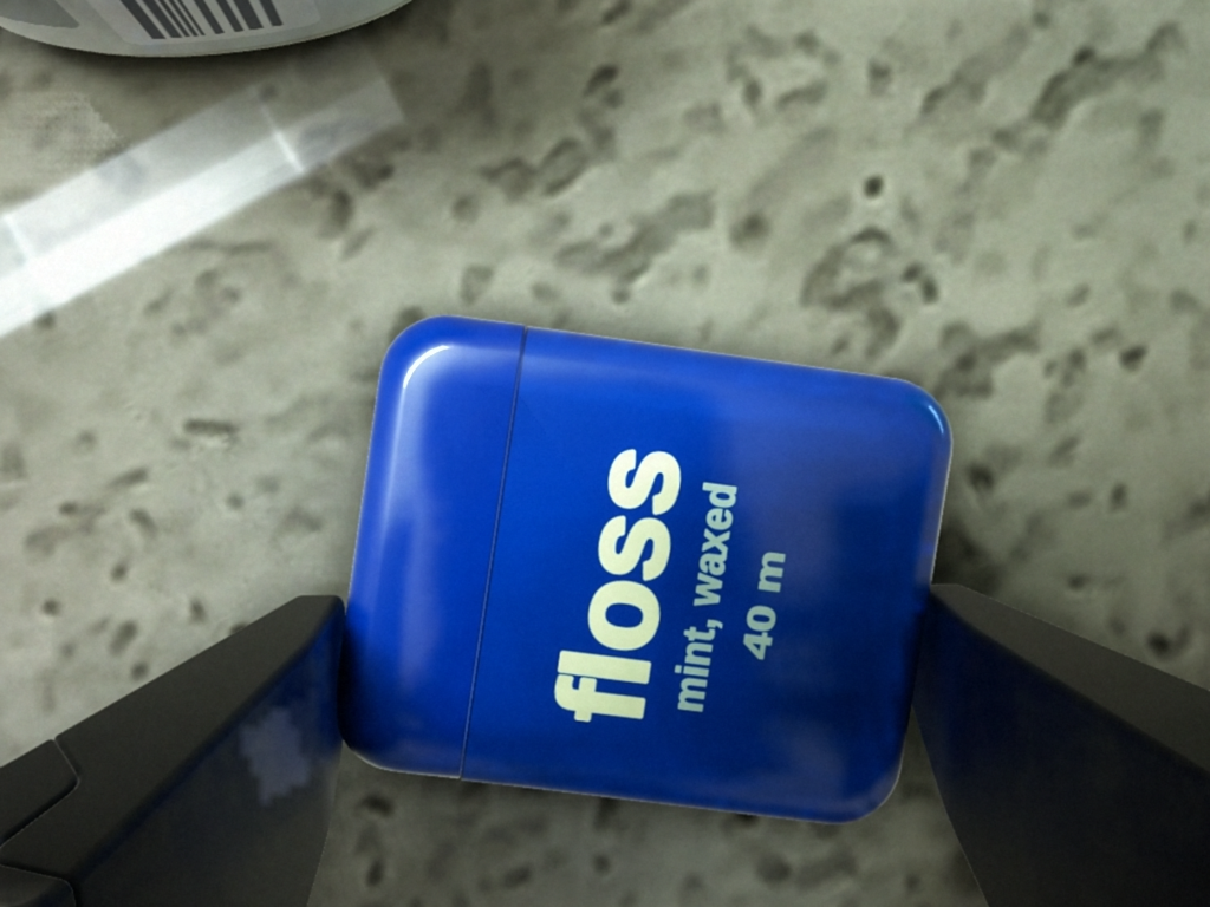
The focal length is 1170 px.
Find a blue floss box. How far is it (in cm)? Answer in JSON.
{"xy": [554, 594], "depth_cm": 10.2}
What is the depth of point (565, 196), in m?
0.123
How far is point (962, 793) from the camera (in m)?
0.099
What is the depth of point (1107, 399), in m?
0.126
